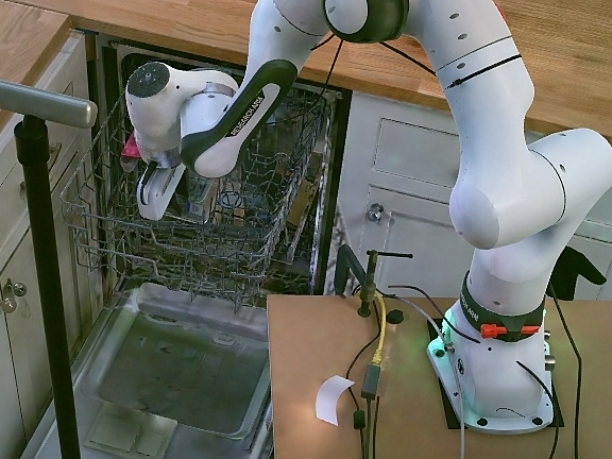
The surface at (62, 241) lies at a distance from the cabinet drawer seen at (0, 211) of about 0.37 m.
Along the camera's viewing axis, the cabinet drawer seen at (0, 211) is 1.89 m out.
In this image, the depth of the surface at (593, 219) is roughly 2.07 m.
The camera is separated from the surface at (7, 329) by 2.04 m.
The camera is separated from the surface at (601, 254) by 2.12 m.
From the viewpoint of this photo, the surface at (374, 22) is 1.49 m away.
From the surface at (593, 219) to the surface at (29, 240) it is 1.01 m.
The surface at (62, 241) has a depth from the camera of 2.25 m.
